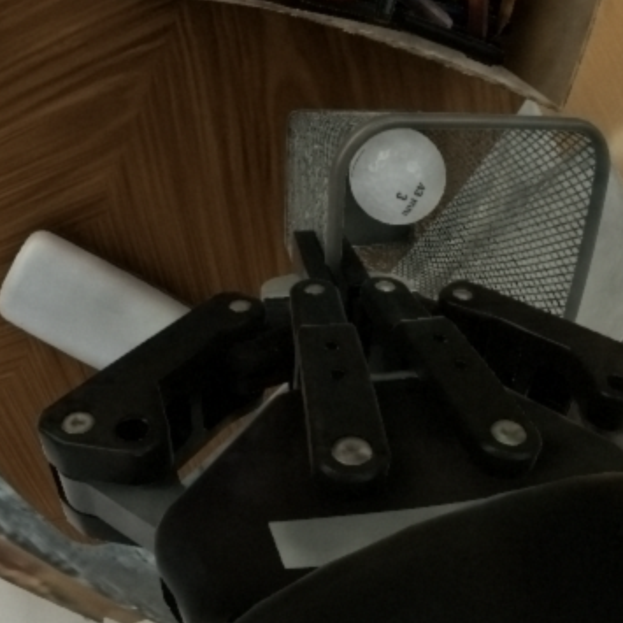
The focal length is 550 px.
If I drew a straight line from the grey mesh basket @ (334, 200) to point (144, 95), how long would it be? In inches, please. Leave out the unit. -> 7.5
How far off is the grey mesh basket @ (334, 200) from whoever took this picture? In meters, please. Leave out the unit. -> 0.137
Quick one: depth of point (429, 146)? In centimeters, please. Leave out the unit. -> 21.8
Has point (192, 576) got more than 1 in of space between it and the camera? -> Yes
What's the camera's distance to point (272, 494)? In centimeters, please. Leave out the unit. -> 7.8
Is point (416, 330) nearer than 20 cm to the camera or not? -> Yes
